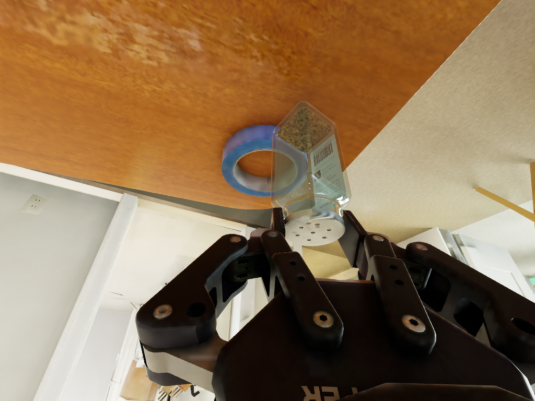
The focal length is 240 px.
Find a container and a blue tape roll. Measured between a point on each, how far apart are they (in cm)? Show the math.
Container: pixel (314, 148), depth ≈ 16.1 cm
Blue tape roll: pixel (261, 189), depth ≈ 33.4 cm
Difference across the image ≈ 4.4 cm
Depth difference = 33.4 - 16.1 = 17.3 cm
Distance = sqrt(difference across the image^2 + depth difference^2) = sqrt(4.4^2 + 17.3^2) = 17.9 cm
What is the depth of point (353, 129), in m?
0.279
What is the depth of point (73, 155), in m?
0.312
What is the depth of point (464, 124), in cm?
118.8
